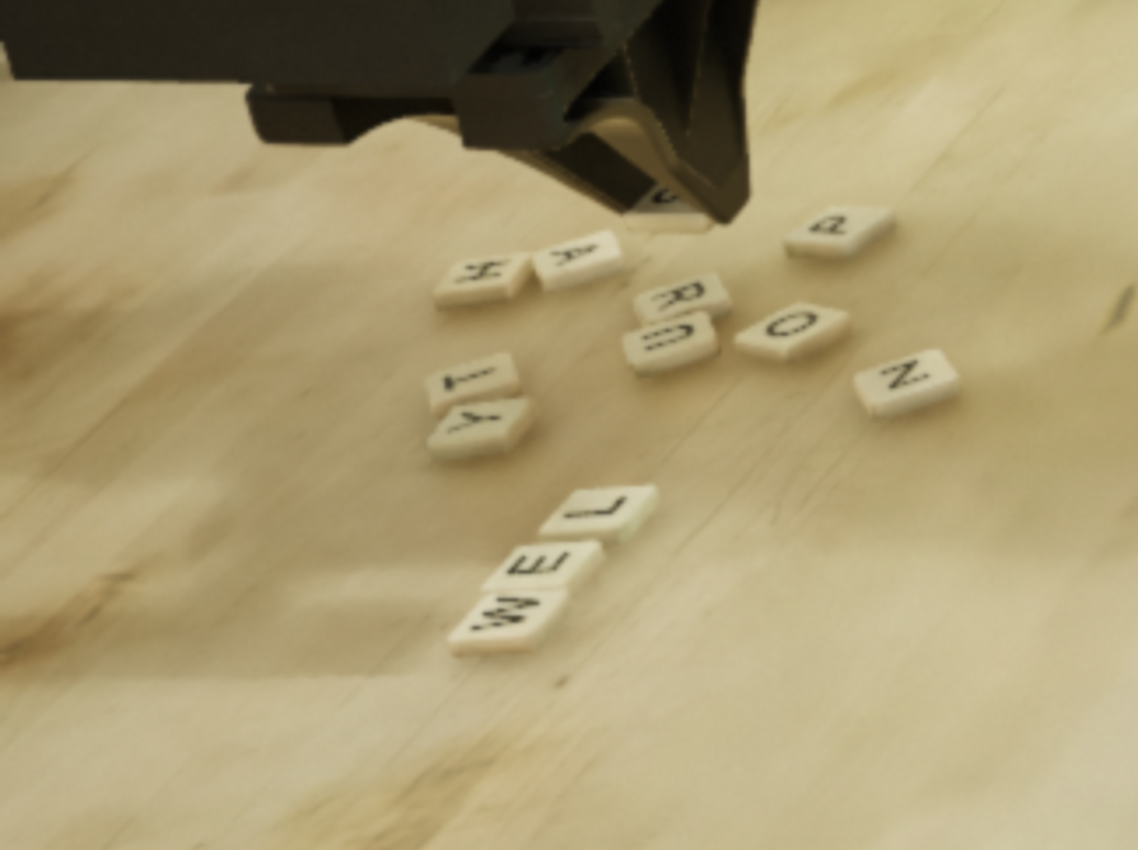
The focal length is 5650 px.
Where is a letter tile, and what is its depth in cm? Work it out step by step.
Location: (565, 271)
Opposite edges: (536, 274), (619, 249)
Span in the image = √((619 − 536)² + (274 − 249)²) = 87 px
Real span ≈ 1.9 cm
Depth = focal length × real span ÷ span in the image = 5650 × 1.9 ÷ 87 = 123.4 cm
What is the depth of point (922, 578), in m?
1.066
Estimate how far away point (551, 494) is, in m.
1.150
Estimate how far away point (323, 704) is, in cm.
107.9
